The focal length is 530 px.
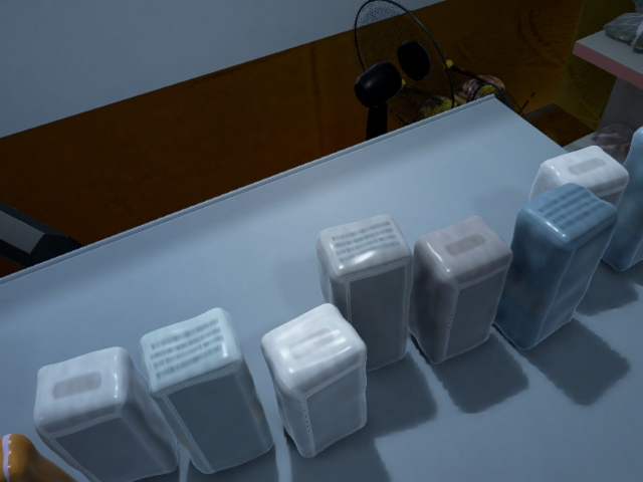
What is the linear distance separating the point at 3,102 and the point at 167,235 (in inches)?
55.25

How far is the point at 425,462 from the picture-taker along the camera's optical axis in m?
0.497

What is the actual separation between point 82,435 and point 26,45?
1.654 meters

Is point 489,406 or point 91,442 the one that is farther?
point 489,406

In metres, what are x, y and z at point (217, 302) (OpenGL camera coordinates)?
(-0.125, -0.074, -0.639)

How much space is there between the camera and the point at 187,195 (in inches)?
91.84

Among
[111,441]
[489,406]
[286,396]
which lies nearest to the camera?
[286,396]

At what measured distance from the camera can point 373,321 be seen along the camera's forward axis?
489mm

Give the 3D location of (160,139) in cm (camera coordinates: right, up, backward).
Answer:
(-63.5, 40.2, -209.4)

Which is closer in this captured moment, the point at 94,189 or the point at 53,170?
the point at 53,170

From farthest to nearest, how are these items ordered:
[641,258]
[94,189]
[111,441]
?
[94,189] > [641,258] > [111,441]

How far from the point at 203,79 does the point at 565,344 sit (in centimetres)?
176.1

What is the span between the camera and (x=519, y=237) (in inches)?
19.09

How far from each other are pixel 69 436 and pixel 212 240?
342mm

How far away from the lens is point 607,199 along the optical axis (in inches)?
20.96

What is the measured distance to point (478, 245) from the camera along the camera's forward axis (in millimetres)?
472

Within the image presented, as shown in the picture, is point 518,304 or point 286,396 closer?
point 286,396

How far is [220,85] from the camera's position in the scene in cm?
205.8

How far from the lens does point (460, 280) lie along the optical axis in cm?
45.6

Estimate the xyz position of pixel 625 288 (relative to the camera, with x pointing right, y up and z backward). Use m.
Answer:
(0.348, -0.055, -0.609)

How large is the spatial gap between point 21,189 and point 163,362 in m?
1.895

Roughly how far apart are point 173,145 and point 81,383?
1843 mm

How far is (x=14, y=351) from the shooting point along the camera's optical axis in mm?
614
